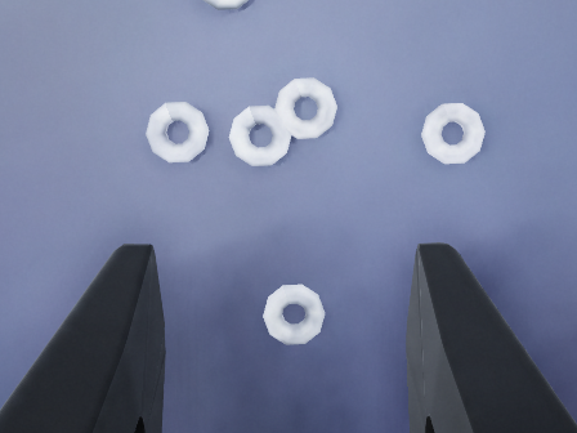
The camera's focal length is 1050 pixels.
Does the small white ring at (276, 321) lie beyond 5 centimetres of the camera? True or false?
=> True.
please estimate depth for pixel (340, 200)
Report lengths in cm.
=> Approx. 11.2 centimetres.
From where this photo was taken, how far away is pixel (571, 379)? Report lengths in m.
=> Approx. 0.114 metres.
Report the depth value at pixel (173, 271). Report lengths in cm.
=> Approx. 11.3 centimetres.
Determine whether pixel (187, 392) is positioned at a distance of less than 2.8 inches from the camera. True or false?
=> False.
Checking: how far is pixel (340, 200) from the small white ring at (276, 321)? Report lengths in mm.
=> Approx. 15 millimetres.
